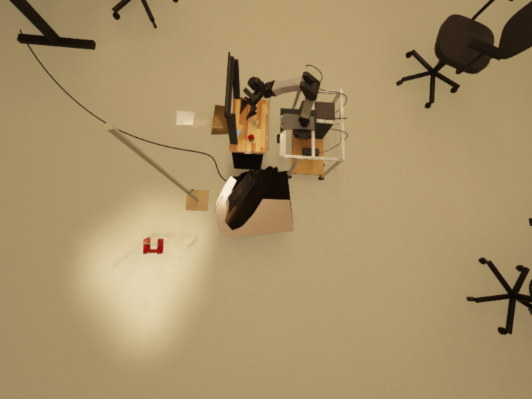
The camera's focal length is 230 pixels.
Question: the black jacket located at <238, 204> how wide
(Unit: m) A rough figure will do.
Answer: 0.2 m

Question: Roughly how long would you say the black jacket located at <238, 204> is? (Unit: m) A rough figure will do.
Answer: 0.4 m

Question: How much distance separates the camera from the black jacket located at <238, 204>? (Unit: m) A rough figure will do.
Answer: 1.5 m

